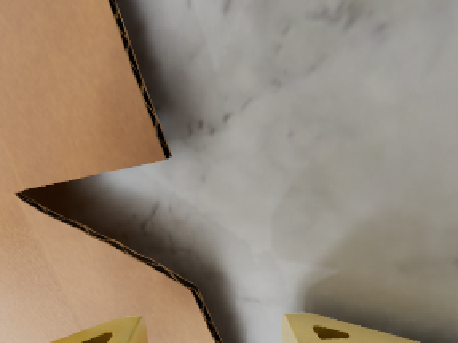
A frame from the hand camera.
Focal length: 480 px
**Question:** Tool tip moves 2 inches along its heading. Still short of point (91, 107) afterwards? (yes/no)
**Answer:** no

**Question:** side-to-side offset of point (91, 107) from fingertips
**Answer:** left: 0.9 inches

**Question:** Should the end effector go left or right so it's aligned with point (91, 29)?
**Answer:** left

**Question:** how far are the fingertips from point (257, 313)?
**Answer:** 0.5 inches

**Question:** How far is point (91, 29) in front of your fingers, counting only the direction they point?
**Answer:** 0.7 inches

